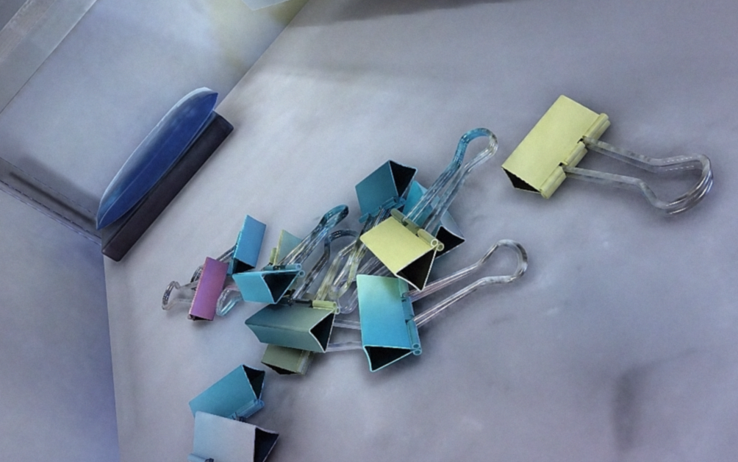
Operator: In this picture, how far from the camera is the pale clip at 251,446? Use meters. Roughly is fine.
Robot: That's 0.14 m.
Operator: the light blue clip at 381,296 vs the spot at pixel 572,348, which is further away
Robot: The light blue clip at 381,296, by depth.
Operator: Give the 3D distance separating the yellow clip at 534,156 and the light blue clip at 381,296. Use meters. Roughly is fine.
Robot: I'd say 0.06 m.
Operator: The spot at pixel 119,162 is how far from the camera? Use meters. Roughly is fine.
Robot: I'd say 0.43 m.
